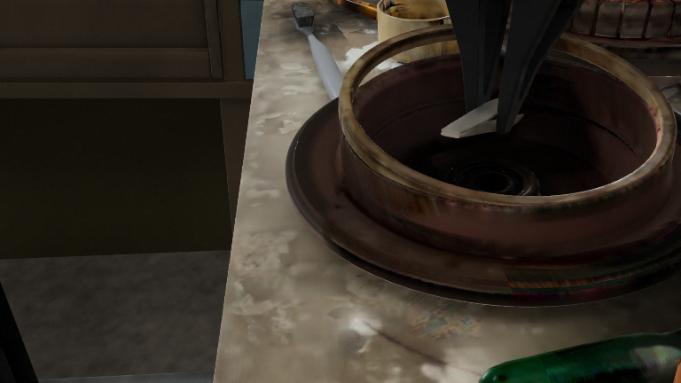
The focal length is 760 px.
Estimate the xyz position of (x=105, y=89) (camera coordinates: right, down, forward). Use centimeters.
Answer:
(-32.8, -14.3, 105.7)

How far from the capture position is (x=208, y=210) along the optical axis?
1.56 m

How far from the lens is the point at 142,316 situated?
1456 mm

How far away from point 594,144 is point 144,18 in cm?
77.4

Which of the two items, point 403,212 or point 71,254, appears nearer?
point 403,212

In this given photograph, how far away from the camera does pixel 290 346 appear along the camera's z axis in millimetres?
298

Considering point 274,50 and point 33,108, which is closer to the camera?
point 274,50

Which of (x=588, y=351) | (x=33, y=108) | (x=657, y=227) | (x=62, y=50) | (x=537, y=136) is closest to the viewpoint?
(x=588, y=351)

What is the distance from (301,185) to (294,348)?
73mm

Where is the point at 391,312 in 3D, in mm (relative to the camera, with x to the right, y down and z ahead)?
(21, 50, 312)

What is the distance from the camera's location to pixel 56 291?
5.025ft

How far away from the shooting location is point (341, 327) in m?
0.31

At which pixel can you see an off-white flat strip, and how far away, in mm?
(470, 120), 302 mm

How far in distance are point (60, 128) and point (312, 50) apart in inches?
42.05

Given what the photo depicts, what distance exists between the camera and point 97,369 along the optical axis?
1.35m

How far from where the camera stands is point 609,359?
0.25 meters

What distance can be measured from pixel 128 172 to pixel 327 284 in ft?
4.12

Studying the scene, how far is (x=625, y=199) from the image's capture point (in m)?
0.29

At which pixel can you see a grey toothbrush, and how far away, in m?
[325,72], 0.489 m
